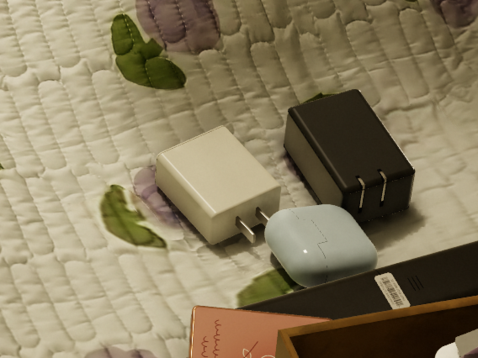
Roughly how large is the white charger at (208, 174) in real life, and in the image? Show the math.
Real size ≈ 5.8 cm
Edge pixels: (180, 143), (255, 225)
Size in pixels = √((255 − 180)² + (225 − 143)²) = 111 px
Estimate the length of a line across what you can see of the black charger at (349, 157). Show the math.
Real size ≈ 7.3 cm
Edge pixels: (311, 100), (387, 214)
Size in pixels = √((387 − 311)² + (214 − 100)²) = 137 px
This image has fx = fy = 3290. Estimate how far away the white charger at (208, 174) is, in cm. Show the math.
Distance = focal length × real size / size in pixels = 3290 × 5.8 / 111 = 171.9 cm
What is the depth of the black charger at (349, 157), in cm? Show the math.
Distance = focal length × real size / size in pixels = 3290 × 7.3 / 137 = 175.3 cm
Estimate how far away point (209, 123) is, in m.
1.757
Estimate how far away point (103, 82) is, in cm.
176.5
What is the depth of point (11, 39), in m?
1.771
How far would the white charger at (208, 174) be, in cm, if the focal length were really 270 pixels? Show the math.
Distance = focal length × real size / size in pixels = 270 × 5.8 / 111 = 14.1 cm
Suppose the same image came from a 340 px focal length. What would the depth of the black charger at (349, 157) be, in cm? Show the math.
Distance = focal length × real size / size in pixels = 340 × 7.3 / 137 = 18.1 cm
